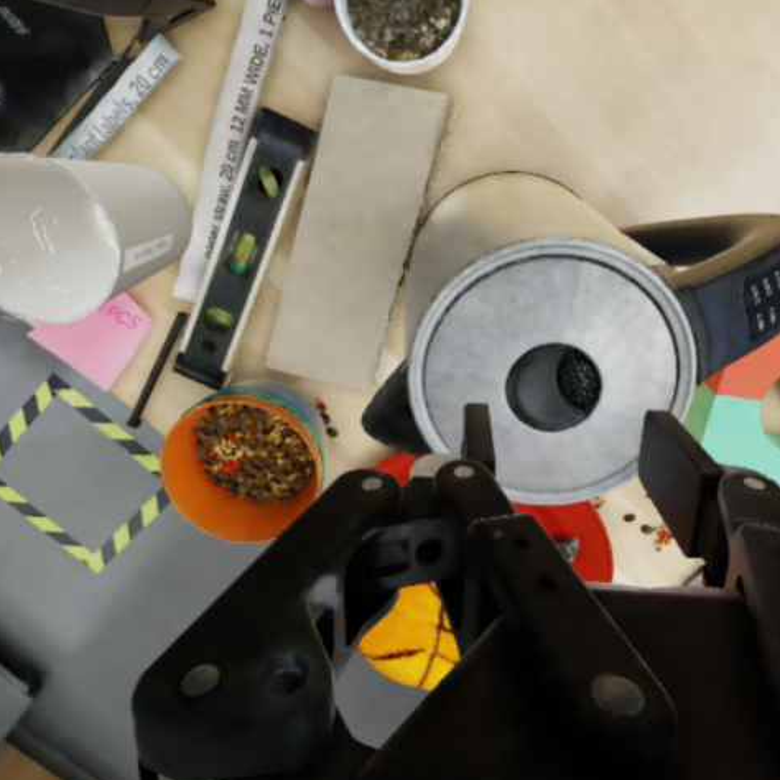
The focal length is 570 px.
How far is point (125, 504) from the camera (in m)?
1.71
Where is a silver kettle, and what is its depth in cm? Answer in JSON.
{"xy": [533, 308], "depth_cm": 21.8}
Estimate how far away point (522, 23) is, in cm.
38.8
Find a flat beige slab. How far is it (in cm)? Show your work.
Pixel: (349, 331)
Opposite edges: (325, 381), (397, 85)
Size in pixels = sqrt((397 - 325)**2 + (381 - 85)**2) = 305 px
Actual size ~ 22.8 cm
Distance = focal length * actual size / size in pixels = 570 * 22.8 / 305 = 42.6 cm
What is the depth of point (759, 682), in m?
0.07
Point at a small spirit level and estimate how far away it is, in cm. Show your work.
Pixel: (272, 191)
Opposite edges: (198, 383), (292, 118)
Size in pixels = sqrt((292 - 198)**2 + (383 - 118)**2) = 281 px
Actual size ~ 21.9 cm
Distance = focal length * actual size / size in pixels = 570 * 21.9 / 281 = 44.4 cm
